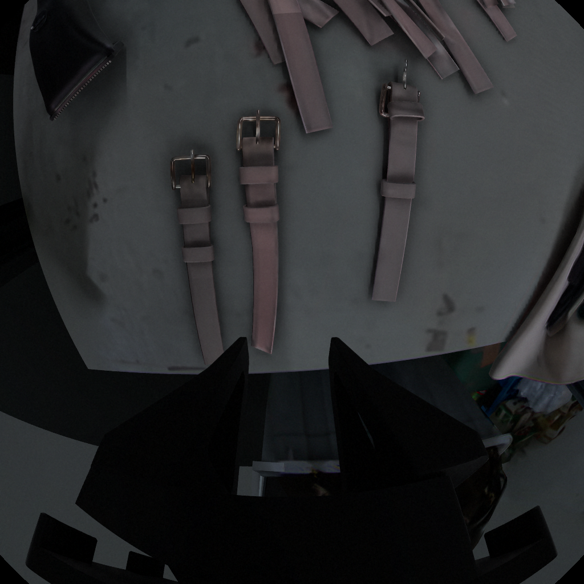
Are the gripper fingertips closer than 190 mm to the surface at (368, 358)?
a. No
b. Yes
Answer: b
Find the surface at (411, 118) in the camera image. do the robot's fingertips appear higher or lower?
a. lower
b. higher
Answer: a
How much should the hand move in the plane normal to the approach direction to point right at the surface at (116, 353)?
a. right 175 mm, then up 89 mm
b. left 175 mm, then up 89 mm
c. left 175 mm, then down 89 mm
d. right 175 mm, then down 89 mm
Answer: c
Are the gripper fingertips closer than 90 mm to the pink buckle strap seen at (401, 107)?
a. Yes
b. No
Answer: b
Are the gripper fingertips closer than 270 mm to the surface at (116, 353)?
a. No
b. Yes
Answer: b
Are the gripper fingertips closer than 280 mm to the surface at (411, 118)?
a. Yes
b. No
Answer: a
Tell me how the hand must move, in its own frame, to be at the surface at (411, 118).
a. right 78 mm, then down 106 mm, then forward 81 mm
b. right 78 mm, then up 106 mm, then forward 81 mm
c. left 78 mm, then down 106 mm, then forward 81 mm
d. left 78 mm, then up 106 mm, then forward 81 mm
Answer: b
